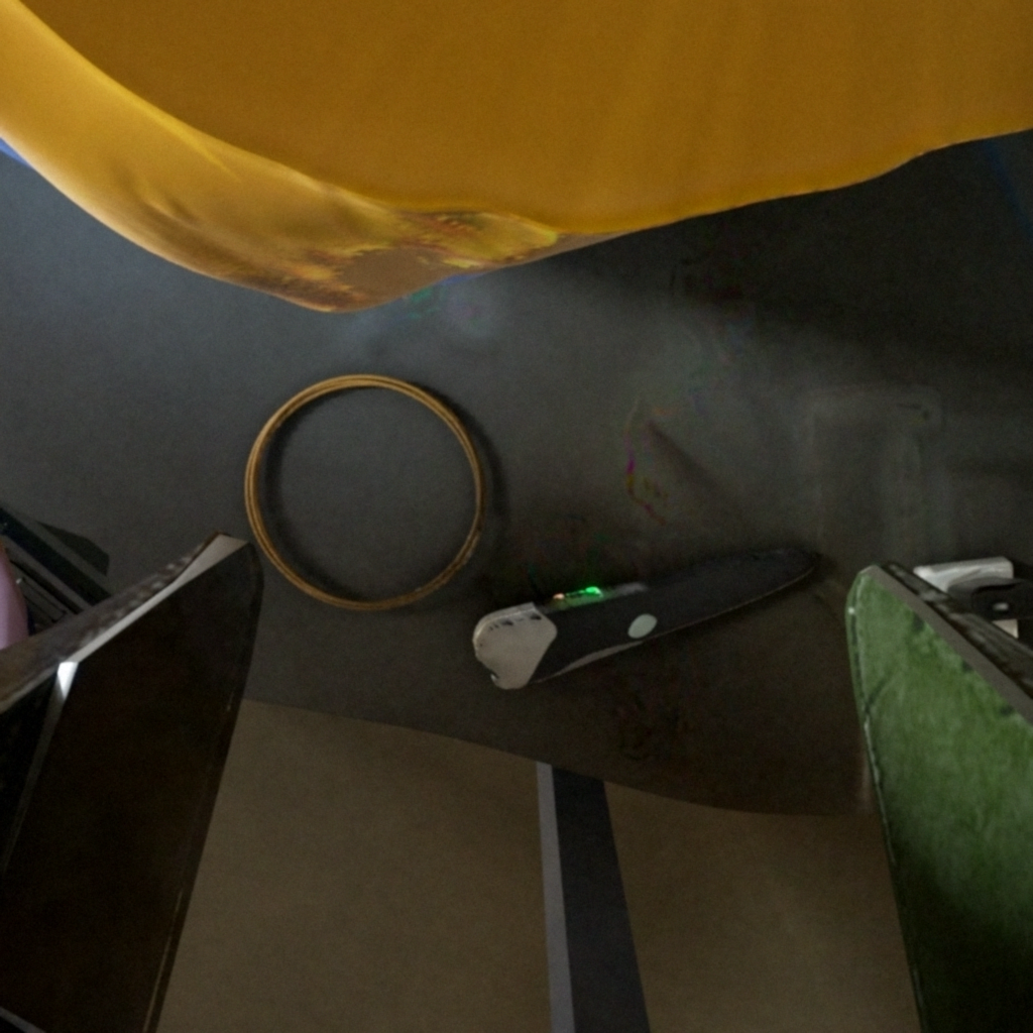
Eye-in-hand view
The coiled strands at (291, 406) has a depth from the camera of 520 mm.
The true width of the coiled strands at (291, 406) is 122 mm.
